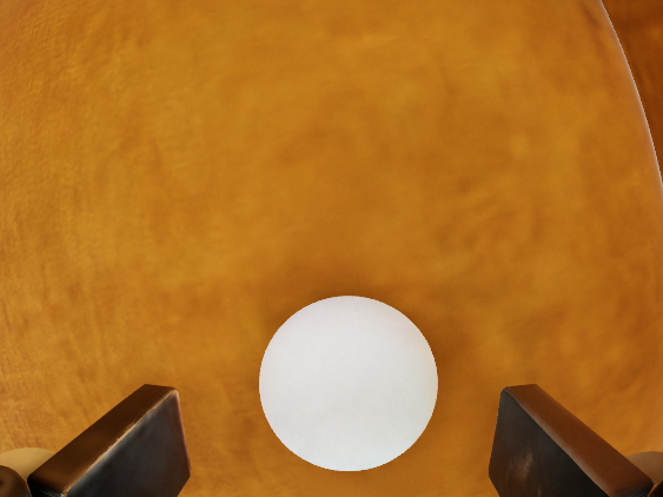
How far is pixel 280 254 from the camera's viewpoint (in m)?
0.093

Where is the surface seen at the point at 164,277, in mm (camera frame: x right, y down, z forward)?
(-44, 7, 95)

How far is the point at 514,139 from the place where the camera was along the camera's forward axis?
0.296ft

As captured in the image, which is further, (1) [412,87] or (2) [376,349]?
(1) [412,87]

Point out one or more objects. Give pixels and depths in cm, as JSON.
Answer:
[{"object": "white ball", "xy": [353, 417], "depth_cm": 5.8}]

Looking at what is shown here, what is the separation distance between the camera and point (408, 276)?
9.3 centimetres

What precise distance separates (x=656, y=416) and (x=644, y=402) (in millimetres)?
12

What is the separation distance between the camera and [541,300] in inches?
3.64

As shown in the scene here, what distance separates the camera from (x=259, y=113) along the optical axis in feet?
0.299

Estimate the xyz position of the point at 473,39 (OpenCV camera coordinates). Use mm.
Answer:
(38, -56, 89)

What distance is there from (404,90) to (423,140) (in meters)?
0.014

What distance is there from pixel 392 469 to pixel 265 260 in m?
0.067

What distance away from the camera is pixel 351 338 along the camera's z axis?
0.063 metres

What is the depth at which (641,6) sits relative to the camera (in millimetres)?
86

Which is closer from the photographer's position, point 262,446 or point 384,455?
point 384,455

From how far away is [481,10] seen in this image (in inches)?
3.47

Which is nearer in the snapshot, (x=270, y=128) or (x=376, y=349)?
(x=376, y=349)
